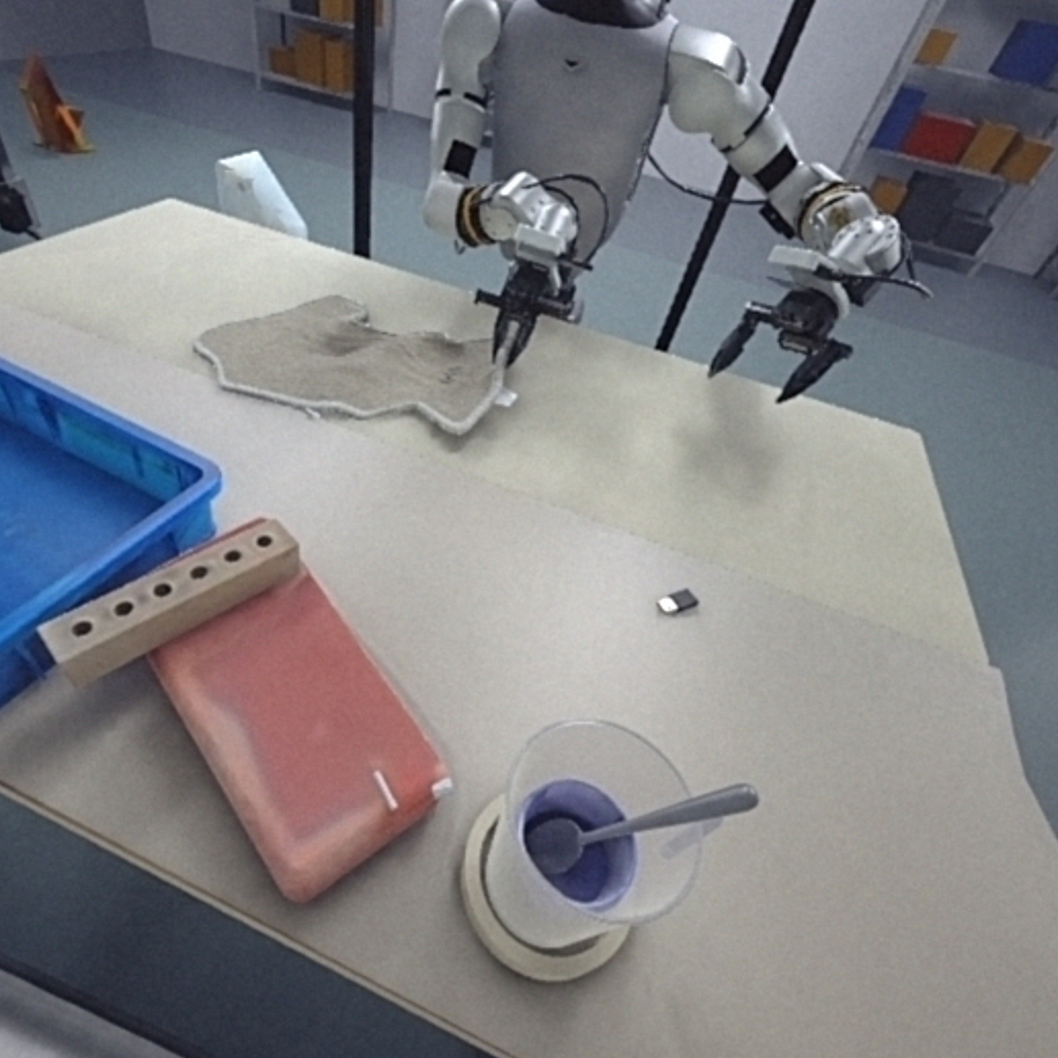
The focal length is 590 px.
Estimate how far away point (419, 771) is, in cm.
33.5
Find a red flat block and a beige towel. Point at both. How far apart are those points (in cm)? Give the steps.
Red flat block: pixel (255, 665), depth ≈ 36.6 cm
Beige towel: pixel (329, 341), depth ≈ 69.6 cm
Difference in the image plane ≈ 32.5 cm
Depth difference = 69.6 - 36.6 = 33.0 cm
Distance = √(difference in the image plane² + depth difference²) = √(32.5² + 33.0²) = 46.3 cm
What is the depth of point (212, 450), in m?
0.563
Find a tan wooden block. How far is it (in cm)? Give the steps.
Pixel: (197, 591)
Opposite edges: (160, 570), (189, 629)
Apparent size = √((189 - 160)² + (629 - 570)²) = 66 px
Actual size ≈ 4.1 cm
Distance from the camera = focal length · actual size / apparent size = 590 · 4.1 / 66 = 36.7 cm
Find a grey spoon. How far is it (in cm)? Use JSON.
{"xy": [556, 843], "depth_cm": 30.6}
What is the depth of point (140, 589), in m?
0.359
